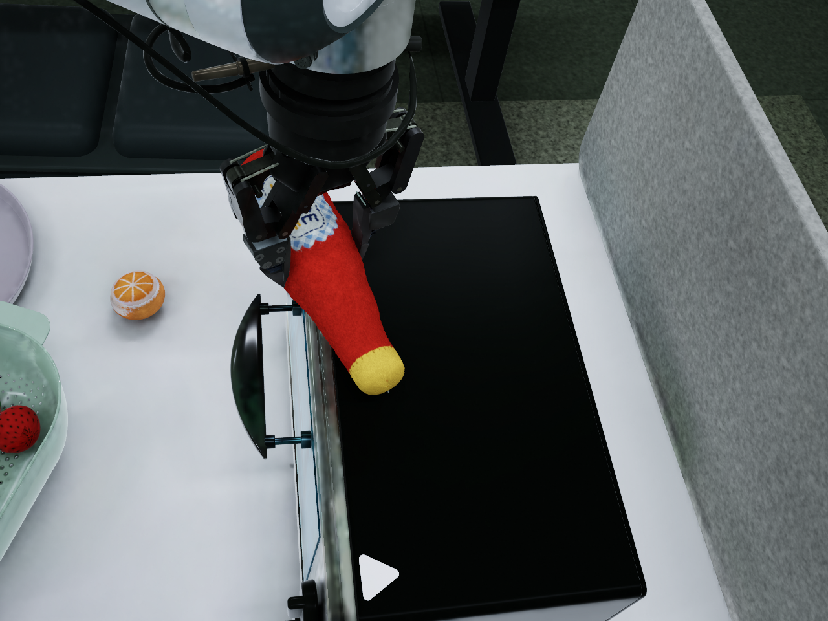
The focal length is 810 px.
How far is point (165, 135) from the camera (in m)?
1.58
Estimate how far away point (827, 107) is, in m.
2.12
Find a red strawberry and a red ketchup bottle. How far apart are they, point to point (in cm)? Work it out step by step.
Red strawberry: pixel (19, 432), depth ≈ 75.4 cm
Red ketchup bottle: pixel (355, 329), depth ≈ 59.1 cm
Offset in the image plane ≈ 34.1 cm
Depth offset = 75.4 − 59.1 = 16.3 cm
Straight-line distance = √(offset in the image plane² + depth offset²) = √(34.1² + 16.3²) = 37.8 cm
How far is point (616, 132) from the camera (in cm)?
95.5
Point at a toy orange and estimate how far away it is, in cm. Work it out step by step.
Pixel: (147, 299)
Edges: (110, 295), (164, 295)
Apparent span = 164 − 110 = 54 px
Real span ≈ 5.5 cm
Distance from the camera = focal length × real span / apparent span = 810 × 5.5 / 54 = 82.5 cm
